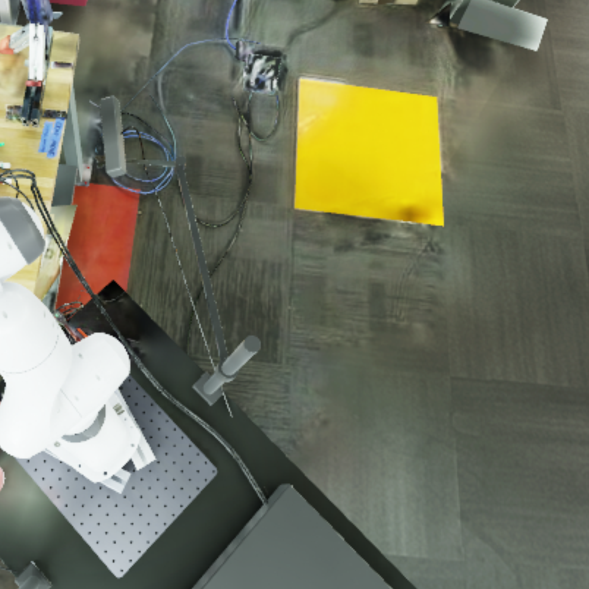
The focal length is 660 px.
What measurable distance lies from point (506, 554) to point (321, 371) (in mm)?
846

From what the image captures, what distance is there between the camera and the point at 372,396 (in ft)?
8.203

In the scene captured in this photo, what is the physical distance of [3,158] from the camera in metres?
1.617

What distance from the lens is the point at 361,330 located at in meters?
2.556

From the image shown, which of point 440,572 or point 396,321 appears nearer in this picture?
point 440,572

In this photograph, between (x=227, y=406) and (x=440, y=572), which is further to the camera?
(x=440, y=572)

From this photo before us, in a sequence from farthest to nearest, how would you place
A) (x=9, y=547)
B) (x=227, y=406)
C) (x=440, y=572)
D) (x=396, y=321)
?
(x=396, y=321), (x=440, y=572), (x=227, y=406), (x=9, y=547)

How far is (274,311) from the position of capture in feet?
8.176

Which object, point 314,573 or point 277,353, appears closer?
point 314,573

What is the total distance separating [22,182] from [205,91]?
124.2 centimetres

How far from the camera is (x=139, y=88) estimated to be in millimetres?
2599

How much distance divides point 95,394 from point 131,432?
1.206ft

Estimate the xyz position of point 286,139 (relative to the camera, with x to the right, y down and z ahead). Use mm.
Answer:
(-37, -643, 2698)

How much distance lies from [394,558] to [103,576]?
122.1 centimetres

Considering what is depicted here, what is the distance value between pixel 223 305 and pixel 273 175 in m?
0.585

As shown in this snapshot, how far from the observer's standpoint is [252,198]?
259.1 cm

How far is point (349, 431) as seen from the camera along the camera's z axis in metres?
2.445

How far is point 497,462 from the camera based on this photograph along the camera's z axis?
2.551 metres

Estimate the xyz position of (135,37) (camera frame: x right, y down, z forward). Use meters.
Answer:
(-0.678, -1.103, 2.658)

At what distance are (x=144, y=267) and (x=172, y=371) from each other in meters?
0.921

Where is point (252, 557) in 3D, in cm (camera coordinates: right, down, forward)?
(-9.5, 53.8, 143.3)

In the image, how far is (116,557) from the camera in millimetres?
1432

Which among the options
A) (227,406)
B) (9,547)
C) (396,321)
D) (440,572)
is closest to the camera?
(9,547)
